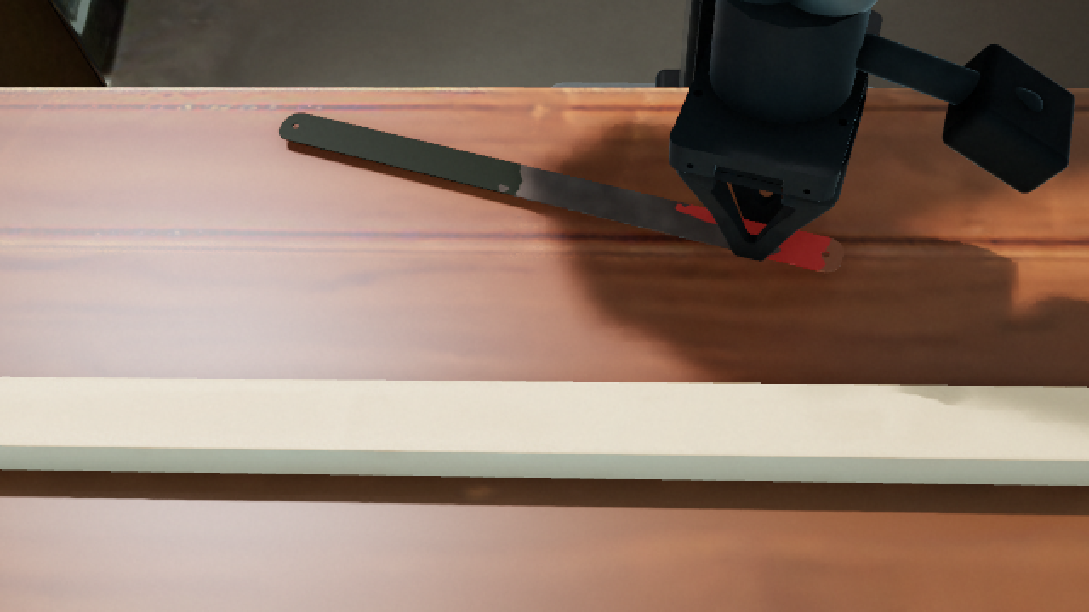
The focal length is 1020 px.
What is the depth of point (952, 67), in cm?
37.9
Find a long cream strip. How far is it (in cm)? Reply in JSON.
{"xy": [55, 419], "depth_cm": 43.1}
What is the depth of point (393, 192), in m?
0.527
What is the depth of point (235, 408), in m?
0.430
